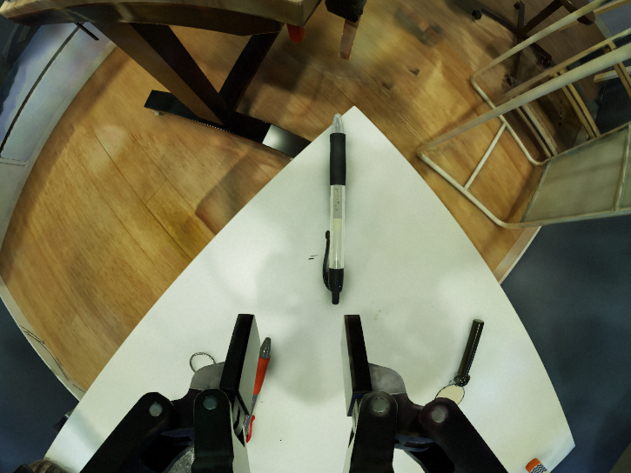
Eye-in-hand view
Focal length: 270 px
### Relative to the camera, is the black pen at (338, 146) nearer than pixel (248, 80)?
Yes.

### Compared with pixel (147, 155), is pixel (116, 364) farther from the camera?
No.

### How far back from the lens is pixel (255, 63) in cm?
74.1 cm or so.

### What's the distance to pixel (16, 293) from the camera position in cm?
90.0 cm.

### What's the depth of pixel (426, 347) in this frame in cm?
It's 21.6 cm away.

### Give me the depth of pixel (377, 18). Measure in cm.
About 88.4 cm.

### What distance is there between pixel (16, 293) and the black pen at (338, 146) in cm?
Looks like 197.5 cm.

